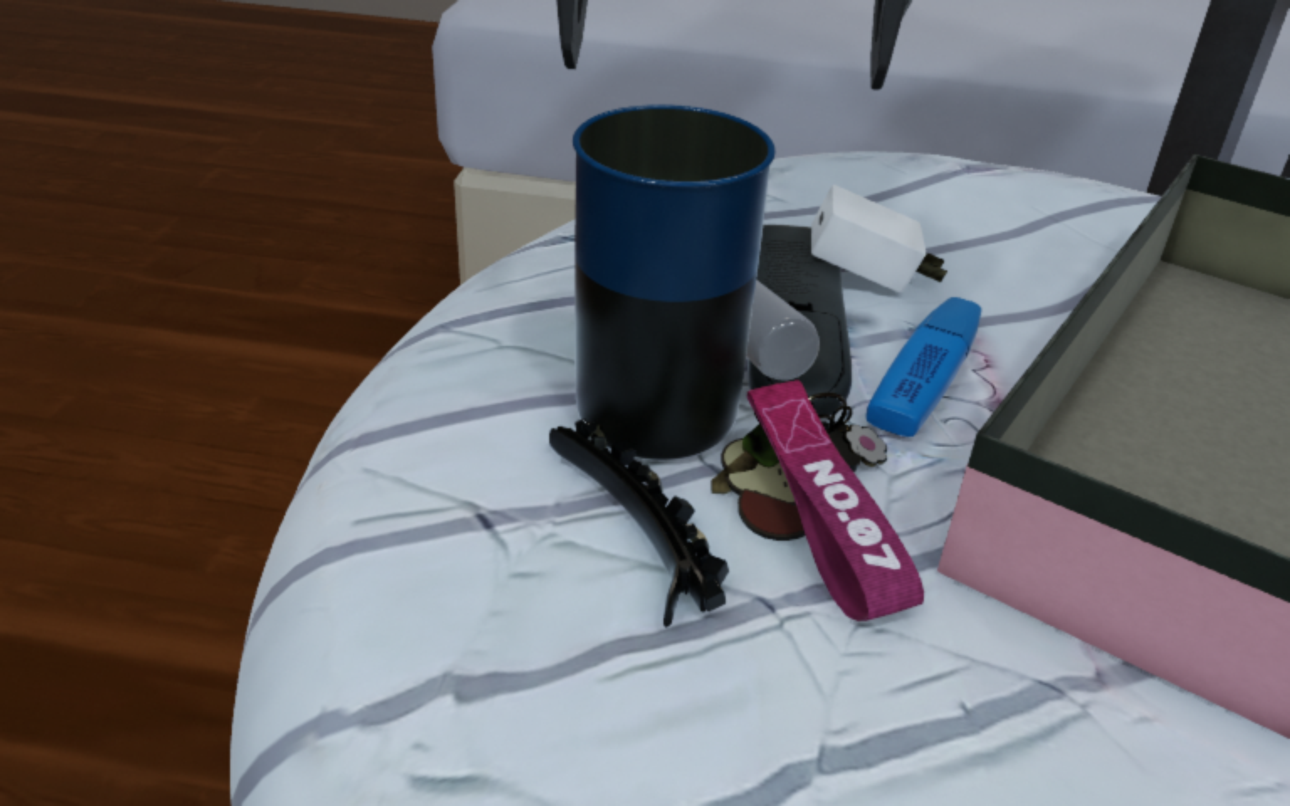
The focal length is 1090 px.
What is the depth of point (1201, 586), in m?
0.312
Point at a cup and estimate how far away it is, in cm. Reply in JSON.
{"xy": [632, 318], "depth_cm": 37.0}
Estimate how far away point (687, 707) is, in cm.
31.5
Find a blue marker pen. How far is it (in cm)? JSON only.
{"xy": [931, 356], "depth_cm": 45.2}
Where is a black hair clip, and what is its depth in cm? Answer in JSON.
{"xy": [573, 447], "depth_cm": 39.7}
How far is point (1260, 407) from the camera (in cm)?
45.4
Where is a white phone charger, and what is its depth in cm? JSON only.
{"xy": [854, 247], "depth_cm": 50.8}
